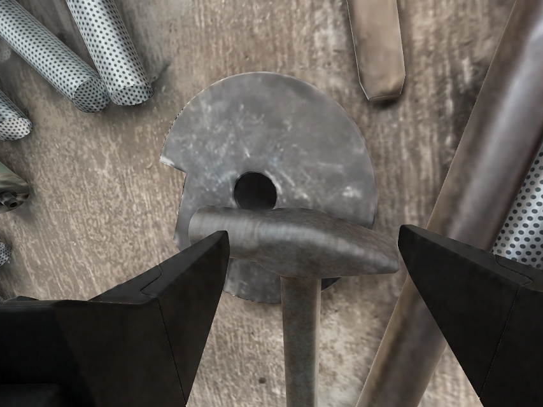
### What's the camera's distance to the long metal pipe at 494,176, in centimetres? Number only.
16.4

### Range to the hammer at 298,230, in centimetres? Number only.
15.8

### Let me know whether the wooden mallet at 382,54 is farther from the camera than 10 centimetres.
Yep

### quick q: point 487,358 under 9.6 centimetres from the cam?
Yep

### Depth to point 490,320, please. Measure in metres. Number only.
0.064

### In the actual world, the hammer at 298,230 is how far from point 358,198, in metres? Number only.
0.057

